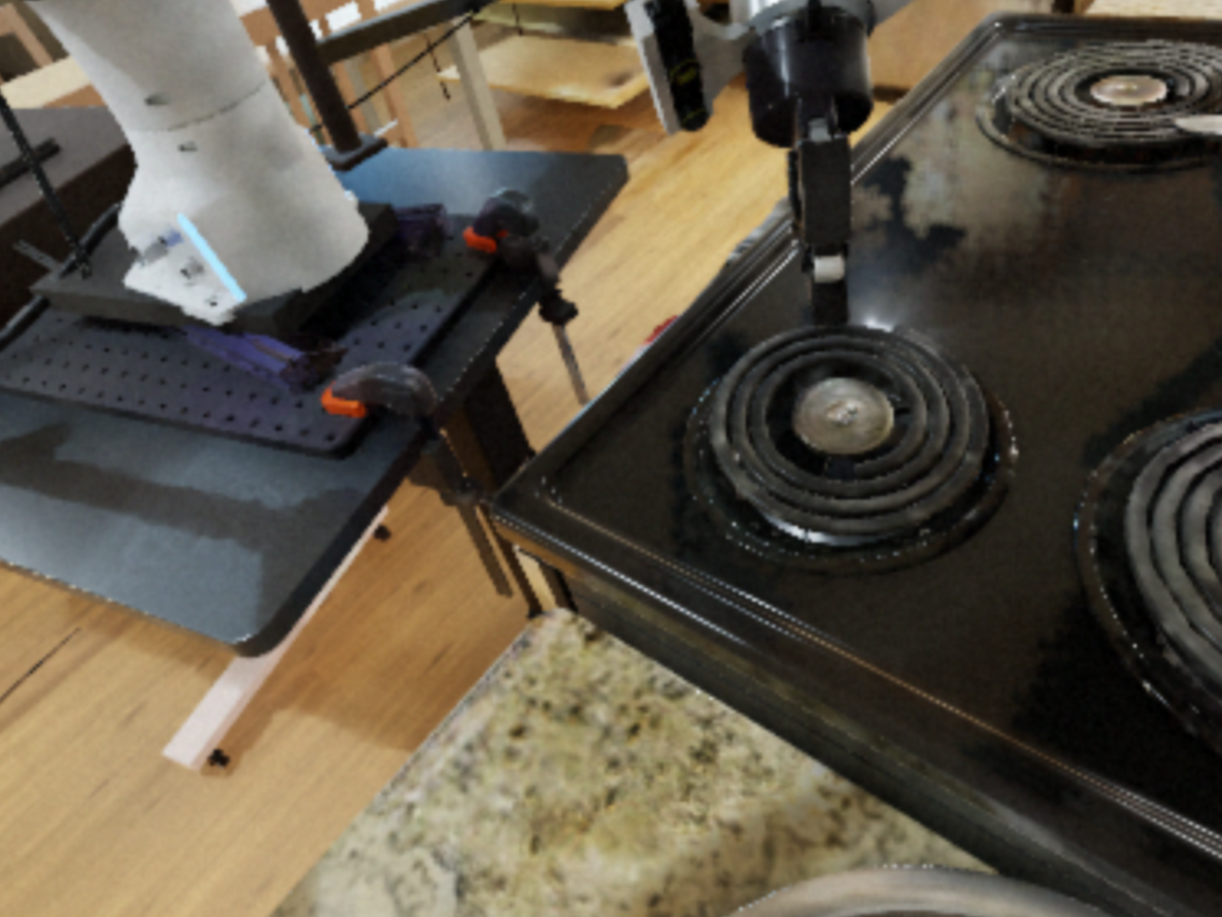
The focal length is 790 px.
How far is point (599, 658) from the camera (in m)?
0.435
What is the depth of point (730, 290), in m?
0.555
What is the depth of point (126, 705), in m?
1.539
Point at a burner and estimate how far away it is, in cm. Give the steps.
Pixel: (845, 422)
Endpoints: (716, 451), (985, 407)
Size in pixels = √((985 - 716)² + (451 - 407)²) = 273 px
True size ≈ 14.6 cm
Distance from the camera = focal length × true size / size in pixels = 790 × 14.6 / 273 = 42.2 cm
